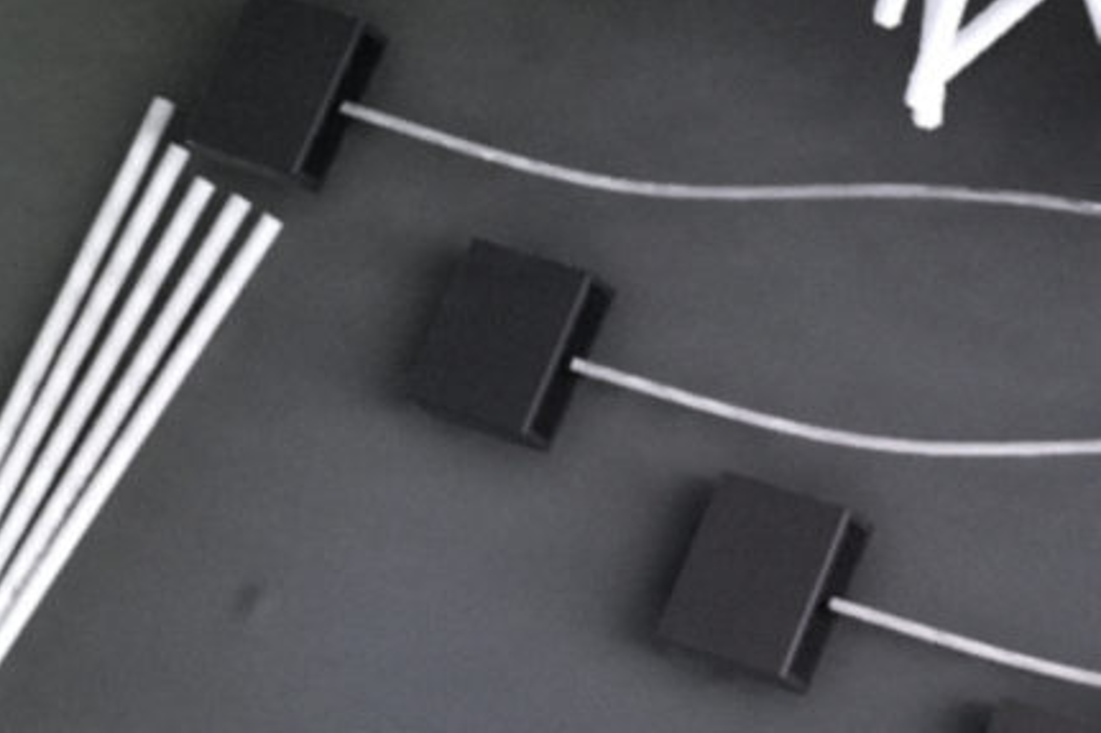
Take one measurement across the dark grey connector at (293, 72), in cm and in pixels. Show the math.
Real size ~ 3.1 cm
Edges: (249, 170), (324, 5)
Size in the image = sqrt((324 - 249)**2 + (170 - 5)**2) = 181 px
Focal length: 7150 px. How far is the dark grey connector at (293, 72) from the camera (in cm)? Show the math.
Depth = focal length * real size / size in the image = 7150 * 3.1 / 181 = 122.5 cm
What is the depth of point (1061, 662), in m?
1.105
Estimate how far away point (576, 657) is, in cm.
114.9
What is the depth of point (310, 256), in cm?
120.4
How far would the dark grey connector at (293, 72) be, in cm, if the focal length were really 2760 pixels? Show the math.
Depth = focal length * real size / size in the image = 2760 * 3.1 / 181 = 47.3 cm
